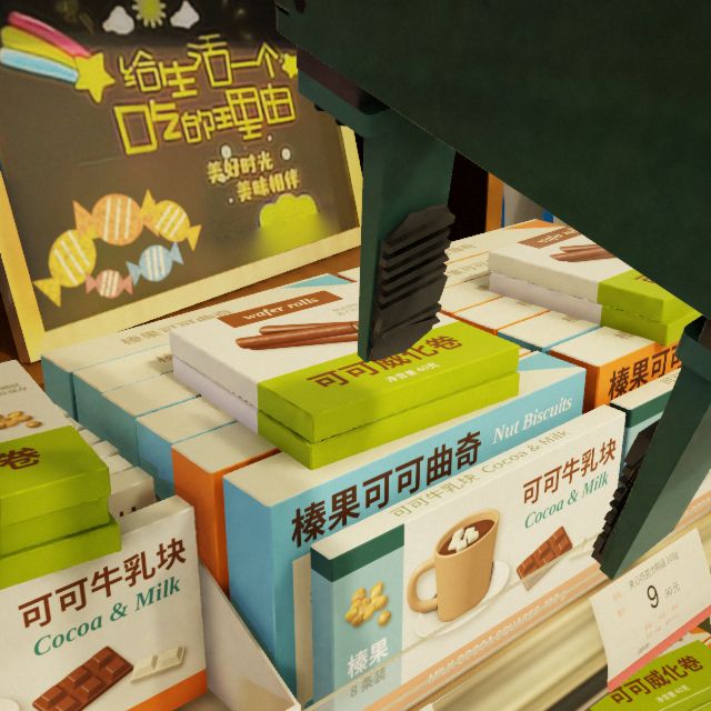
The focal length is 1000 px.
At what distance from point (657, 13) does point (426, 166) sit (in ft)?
0.331

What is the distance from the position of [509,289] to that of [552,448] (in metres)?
0.130

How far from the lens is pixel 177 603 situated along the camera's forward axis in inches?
13.92

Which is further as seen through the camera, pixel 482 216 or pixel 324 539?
pixel 482 216

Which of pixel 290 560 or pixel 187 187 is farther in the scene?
pixel 187 187

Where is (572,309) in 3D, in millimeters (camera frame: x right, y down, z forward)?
(103, -22, 475)

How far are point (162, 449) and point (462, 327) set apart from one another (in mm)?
130

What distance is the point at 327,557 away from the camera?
0.323 meters

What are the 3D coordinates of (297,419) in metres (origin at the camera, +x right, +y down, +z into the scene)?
(-0.020, 0.022, 0.343)

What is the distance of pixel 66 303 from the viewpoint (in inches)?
22.39

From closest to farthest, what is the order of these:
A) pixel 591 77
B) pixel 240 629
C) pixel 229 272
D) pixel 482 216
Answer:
pixel 591 77
pixel 240 629
pixel 229 272
pixel 482 216

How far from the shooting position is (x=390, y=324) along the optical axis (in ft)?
0.897

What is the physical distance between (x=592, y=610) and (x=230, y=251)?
13.53 inches

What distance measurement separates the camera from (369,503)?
1.156 ft

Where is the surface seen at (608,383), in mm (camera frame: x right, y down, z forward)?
(108, 12, 431)

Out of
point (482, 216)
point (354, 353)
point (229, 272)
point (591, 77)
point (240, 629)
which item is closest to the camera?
point (591, 77)

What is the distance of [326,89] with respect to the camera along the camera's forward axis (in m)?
0.232

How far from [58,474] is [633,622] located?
0.877 feet

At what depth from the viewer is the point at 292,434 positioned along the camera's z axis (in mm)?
346

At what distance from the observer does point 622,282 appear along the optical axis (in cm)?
46.0

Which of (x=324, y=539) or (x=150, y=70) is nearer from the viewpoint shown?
(x=324, y=539)

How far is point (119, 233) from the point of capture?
0.595m

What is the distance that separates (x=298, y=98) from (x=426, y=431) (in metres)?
0.402
